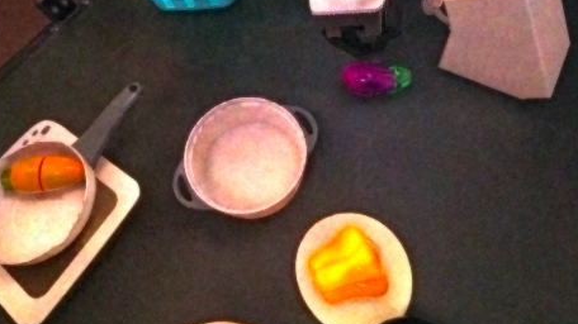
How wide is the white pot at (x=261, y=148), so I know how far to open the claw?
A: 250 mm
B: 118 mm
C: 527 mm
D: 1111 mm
B
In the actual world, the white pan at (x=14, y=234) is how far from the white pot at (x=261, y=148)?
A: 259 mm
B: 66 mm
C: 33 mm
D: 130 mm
A
